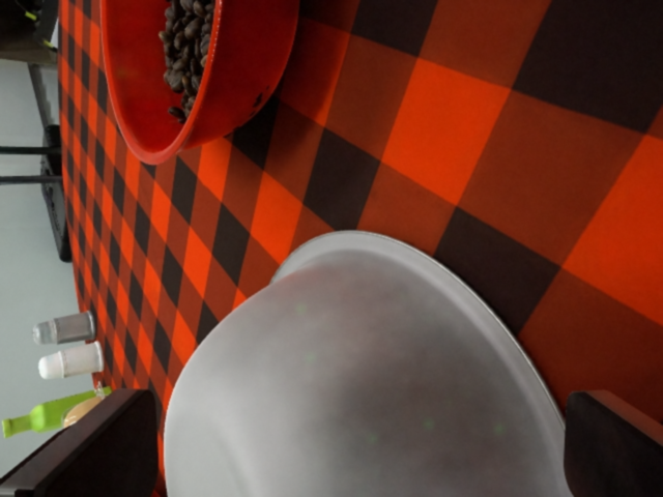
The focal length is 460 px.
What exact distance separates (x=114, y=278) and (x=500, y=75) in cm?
51.1

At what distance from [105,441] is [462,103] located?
13.7 cm

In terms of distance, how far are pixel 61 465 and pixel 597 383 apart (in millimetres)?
128

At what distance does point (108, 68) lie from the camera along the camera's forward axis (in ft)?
0.894

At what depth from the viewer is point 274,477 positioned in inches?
5.12

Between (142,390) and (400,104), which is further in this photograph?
(400,104)

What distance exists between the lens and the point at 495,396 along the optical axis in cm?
14.2

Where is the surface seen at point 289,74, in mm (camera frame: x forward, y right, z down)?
(227, -21, -86)

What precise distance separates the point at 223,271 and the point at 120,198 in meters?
0.243

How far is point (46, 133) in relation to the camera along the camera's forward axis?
1.589 metres

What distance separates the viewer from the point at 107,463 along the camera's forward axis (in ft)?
0.242

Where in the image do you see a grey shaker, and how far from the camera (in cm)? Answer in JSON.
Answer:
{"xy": [47, 335], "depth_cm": 62.0}

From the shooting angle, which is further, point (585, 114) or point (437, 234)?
point (437, 234)

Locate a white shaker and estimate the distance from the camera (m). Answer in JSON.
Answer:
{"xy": [81, 360], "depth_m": 0.614}

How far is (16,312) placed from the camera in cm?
140.9

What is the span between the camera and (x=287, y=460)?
0.130 meters

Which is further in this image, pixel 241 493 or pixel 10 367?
pixel 10 367

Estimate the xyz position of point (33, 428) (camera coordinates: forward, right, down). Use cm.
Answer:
(55.2, -35.8, 21.6)

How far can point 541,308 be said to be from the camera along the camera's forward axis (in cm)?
13.8
